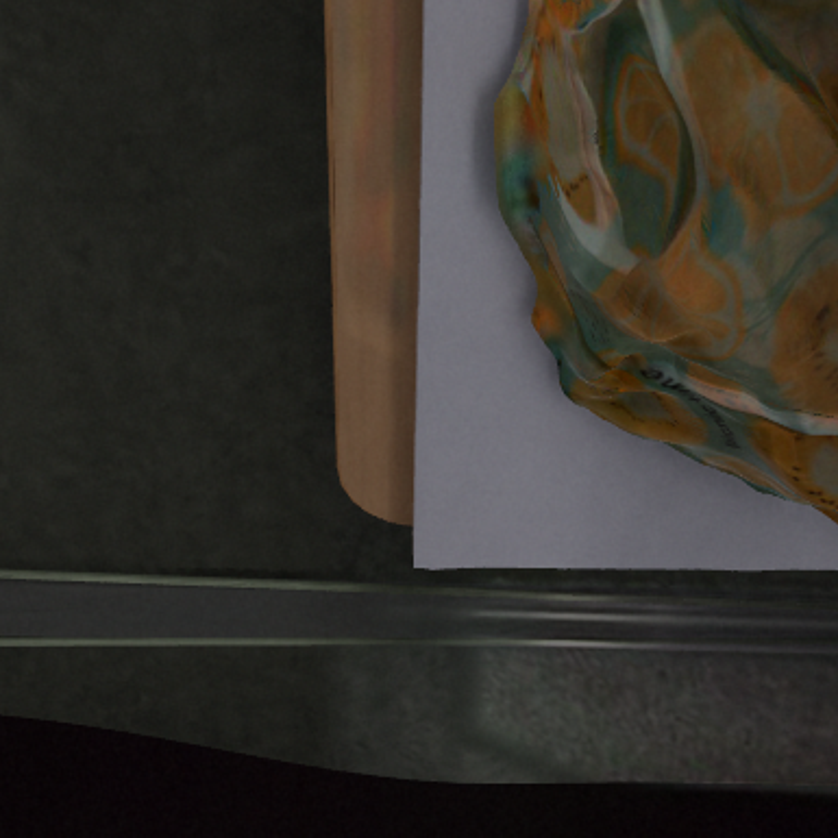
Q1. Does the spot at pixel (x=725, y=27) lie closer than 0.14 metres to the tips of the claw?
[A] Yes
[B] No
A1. B

